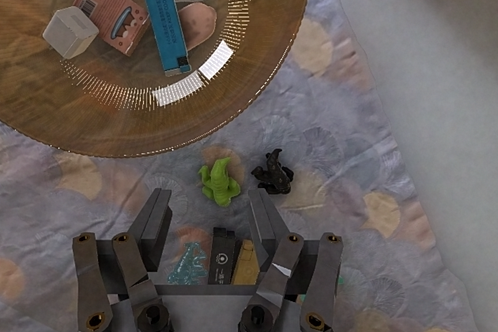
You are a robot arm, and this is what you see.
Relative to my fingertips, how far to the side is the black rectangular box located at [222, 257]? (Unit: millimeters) Right: 12 millimeters.
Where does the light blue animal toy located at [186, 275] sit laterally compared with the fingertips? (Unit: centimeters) Left: 2.4 centimeters.
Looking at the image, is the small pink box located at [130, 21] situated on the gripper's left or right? Left.
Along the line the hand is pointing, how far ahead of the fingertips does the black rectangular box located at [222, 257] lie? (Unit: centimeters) About 5.6 centimeters.
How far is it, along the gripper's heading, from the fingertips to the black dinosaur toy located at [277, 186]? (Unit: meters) About 0.055 meters.
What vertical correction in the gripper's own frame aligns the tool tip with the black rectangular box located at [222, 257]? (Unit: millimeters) Down: 100 millimeters.
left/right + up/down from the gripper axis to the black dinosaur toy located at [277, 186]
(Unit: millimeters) Right: 65 millimeters, down: 16 millimeters.
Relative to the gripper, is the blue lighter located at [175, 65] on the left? Yes.
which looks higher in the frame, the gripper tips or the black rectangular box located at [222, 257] The gripper tips.
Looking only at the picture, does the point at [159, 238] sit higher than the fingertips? No.
